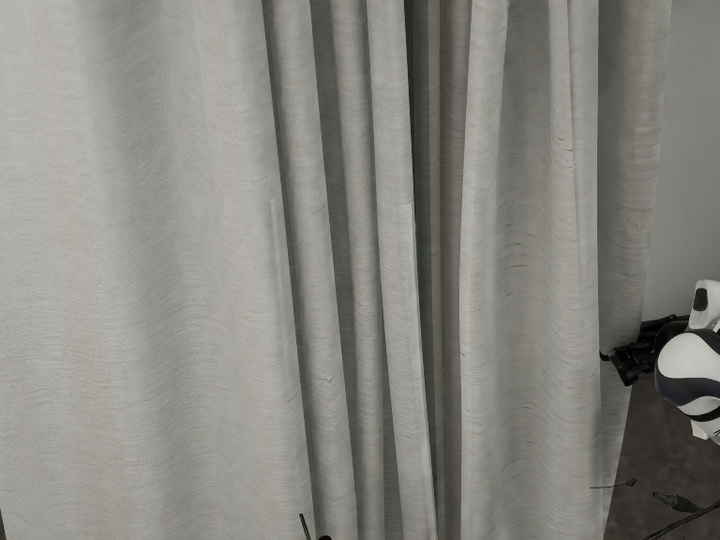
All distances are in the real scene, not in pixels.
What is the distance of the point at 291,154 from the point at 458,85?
0.210 meters

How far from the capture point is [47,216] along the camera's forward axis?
2.777 metres

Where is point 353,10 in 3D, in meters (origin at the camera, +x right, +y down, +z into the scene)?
(-0.007, -0.284, 2.634)

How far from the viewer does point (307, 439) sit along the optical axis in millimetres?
3173

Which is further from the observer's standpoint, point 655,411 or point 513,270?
point 655,411

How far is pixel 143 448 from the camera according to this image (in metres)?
3.018

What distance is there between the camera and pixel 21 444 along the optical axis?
302.7 cm

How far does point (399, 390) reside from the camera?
301.6 cm

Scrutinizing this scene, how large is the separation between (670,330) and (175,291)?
0.648 m

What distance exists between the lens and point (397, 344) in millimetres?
2960

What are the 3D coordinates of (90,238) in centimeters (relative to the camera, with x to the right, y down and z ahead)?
(-31.1, -3.6, 278.3)

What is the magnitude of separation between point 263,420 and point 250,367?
8.6cm

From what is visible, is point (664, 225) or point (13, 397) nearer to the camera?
point (13, 397)

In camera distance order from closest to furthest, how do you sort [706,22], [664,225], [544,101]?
[544,101]
[706,22]
[664,225]

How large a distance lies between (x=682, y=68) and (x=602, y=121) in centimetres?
146.7

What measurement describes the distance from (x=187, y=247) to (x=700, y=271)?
79.38 inches

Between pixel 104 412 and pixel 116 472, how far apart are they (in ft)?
0.350

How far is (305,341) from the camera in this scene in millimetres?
2947

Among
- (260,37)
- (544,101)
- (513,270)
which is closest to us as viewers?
(260,37)

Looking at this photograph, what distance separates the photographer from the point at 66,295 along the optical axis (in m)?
2.859

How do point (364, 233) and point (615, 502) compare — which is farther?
point (615, 502)

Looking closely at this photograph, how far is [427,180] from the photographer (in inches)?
111.93

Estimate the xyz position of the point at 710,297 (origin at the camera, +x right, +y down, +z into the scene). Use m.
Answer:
(0.443, 0.035, 3.043)
